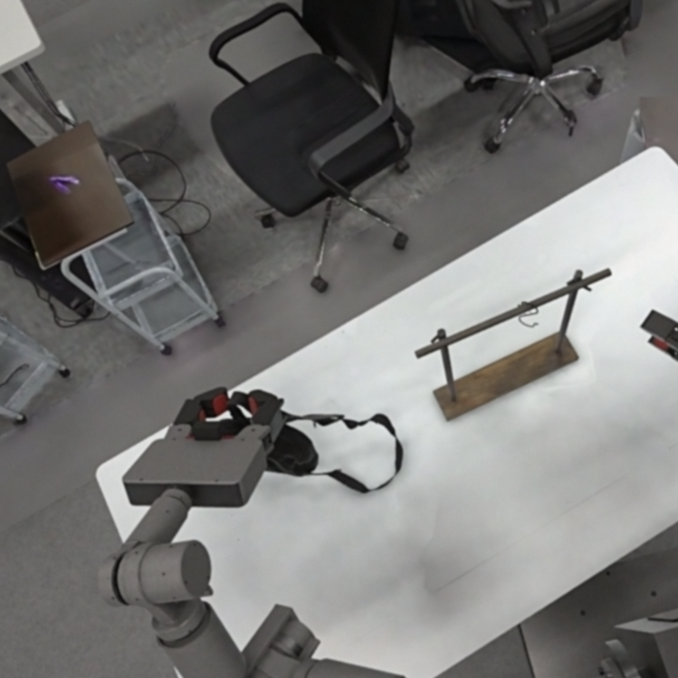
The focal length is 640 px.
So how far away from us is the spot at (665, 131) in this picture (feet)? 5.5 feet
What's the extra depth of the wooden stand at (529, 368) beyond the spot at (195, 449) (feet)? 1.5 feet
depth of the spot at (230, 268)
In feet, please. 8.7 feet
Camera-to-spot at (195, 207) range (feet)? 9.2 feet
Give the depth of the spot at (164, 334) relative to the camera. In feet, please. 8.2 feet
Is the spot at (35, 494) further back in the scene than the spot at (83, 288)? Yes
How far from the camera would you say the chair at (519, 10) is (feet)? 6.5 feet
